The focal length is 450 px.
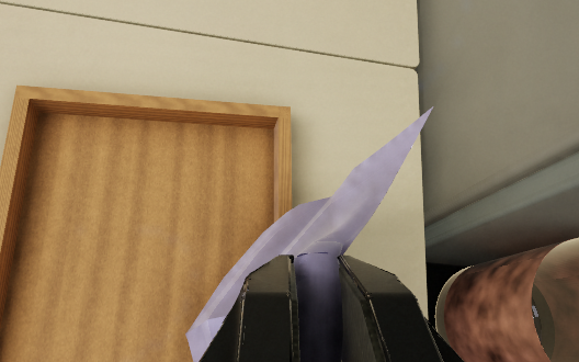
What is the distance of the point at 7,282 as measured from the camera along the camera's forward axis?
0.236 m

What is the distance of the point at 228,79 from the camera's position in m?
0.313

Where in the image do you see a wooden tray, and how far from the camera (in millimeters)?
[76, 101], 261 millimeters

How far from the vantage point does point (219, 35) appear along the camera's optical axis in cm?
32.4

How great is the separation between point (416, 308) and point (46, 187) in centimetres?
24.9

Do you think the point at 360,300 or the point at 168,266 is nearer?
the point at 360,300

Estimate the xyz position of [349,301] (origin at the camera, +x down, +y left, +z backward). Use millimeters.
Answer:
(21, -10, -79)

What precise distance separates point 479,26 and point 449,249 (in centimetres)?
15.4

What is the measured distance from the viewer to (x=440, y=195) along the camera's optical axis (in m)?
0.306

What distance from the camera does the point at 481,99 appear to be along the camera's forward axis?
271mm

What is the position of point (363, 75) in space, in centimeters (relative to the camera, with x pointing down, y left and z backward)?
(-7.7, -5.4, -33.6)

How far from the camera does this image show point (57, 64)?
293mm

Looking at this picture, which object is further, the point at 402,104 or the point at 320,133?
the point at 402,104

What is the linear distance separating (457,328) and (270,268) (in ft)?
0.820

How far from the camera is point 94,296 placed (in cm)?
24.4

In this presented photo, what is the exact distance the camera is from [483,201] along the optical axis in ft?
0.878

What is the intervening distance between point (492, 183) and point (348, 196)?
0.128 metres

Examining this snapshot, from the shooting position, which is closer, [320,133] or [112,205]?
[112,205]
